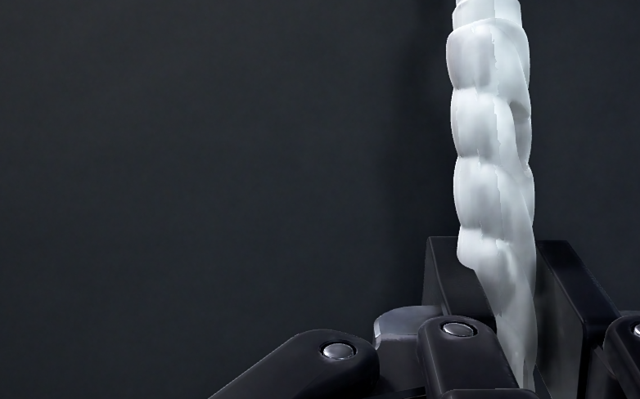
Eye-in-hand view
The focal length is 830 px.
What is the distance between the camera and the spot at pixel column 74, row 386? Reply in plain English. That's 18.1 cm.
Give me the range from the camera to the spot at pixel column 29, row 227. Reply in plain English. 19.6 cm, roughly.
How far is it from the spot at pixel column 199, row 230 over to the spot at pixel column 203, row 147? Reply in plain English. Approximately 2.2 cm.
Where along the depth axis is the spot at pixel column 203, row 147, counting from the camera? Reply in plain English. Around 20.5 cm.
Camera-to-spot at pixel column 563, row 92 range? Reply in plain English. About 21.2 cm.
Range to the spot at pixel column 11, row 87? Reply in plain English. The camera is 21.2 cm from the spot at pixel column 11, row 87.
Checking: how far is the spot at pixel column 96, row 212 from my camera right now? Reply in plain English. It's 19.8 cm away.
